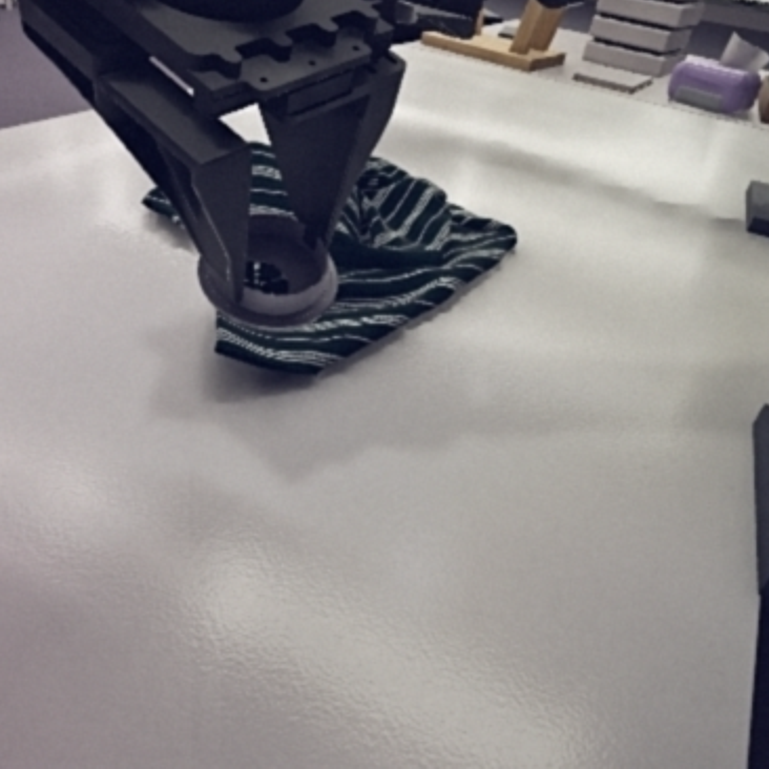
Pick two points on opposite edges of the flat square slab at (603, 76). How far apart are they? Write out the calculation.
True span ≈ 11.7 cm
Endpoints: (579, 71), (644, 86)
Span in the image = √((644 − 579)² + (86 − 71)²) = 67 px
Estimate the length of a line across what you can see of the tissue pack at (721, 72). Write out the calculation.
True span ≈ 12.5 cm
Endpoints: (686, 61), (761, 86)
Span in the image = √((761 − 686)² + (86 − 61)²) = 79 px
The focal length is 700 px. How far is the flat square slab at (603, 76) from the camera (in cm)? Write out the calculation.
Depth = focal length × true span / span in the image = 700 × 11.7 / 67 = 122.2 cm
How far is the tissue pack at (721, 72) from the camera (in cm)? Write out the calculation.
Depth = focal length × true span / span in the image = 700 × 12.5 / 79 = 110.8 cm
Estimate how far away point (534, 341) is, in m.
0.47
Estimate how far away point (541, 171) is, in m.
0.78
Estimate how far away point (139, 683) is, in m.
0.24
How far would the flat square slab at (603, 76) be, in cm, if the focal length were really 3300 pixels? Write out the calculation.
Depth = focal length × true span / span in the image = 3300 × 11.7 / 67 = 576.3 cm
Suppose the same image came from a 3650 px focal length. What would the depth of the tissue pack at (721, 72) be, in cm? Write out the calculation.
Depth = focal length × true span / span in the image = 3650 × 12.5 / 79 = 577.5 cm
